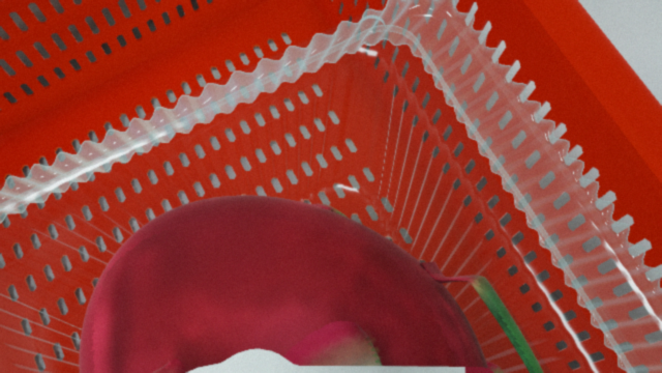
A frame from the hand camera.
The depth of the surface at (656, 49) is 0.278 meters.
In camera coordinates, the surface at (547, 108) has a depth of 0.269 meters.
In camera coordinates, the surface at (652, 27) has a depth of 0.281 meters.
Along the camera's viewing axis, the surface at (124, 109) is 0.264 meters out.
